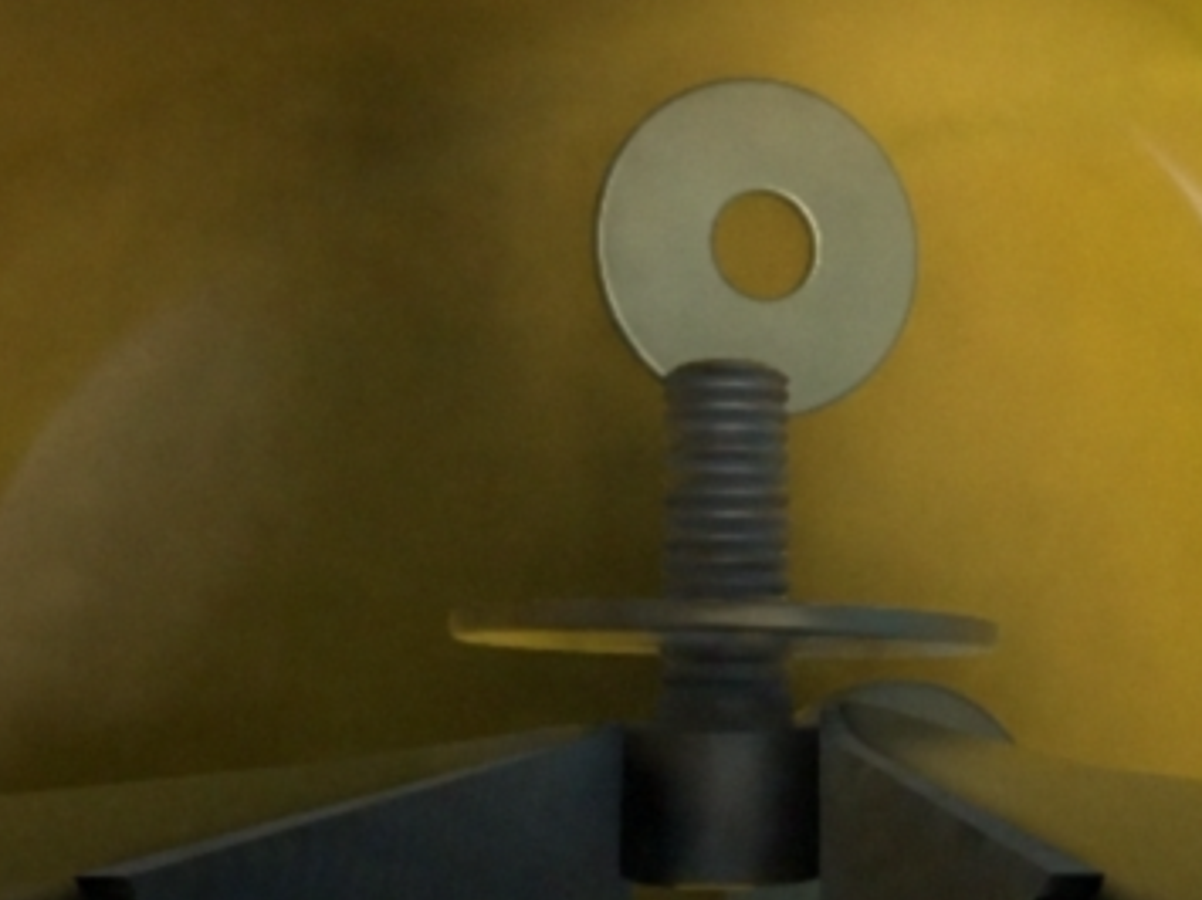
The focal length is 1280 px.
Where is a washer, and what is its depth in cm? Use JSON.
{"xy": [817, 631], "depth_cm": 6.2}
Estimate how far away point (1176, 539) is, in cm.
13.2
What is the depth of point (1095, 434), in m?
0.131
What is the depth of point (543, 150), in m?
0.116
